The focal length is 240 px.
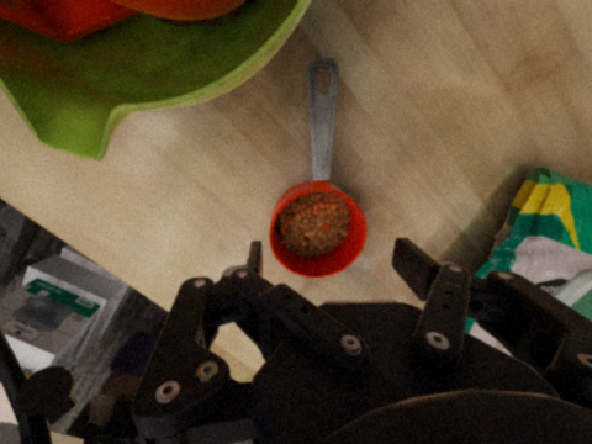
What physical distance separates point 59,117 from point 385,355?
6.50 inches

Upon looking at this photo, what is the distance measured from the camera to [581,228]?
7.81 inches

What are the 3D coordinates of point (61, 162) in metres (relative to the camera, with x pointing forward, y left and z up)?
(0.180, 0.189, 0.048)

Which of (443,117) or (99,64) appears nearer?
(99,64)

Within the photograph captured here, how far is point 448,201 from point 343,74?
5.47 inches

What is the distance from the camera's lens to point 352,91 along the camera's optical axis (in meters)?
0.183

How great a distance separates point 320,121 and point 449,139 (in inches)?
4.50

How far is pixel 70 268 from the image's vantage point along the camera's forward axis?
106.7 centimetres

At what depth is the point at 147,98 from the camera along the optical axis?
130 millimetres

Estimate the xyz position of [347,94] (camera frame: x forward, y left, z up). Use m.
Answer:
(0.183, -0.037, 0.095)

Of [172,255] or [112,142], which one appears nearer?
[112,142]

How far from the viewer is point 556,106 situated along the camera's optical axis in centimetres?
20.0

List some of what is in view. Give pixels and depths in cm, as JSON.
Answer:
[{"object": "small red measuring cup", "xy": [312, 237], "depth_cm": 21.3}]

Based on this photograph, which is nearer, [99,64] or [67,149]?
[67,149]

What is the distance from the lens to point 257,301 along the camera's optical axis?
3.70 inches

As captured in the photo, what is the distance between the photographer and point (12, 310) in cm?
82.6

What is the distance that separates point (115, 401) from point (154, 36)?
4.814ft

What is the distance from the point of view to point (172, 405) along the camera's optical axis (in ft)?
0.186
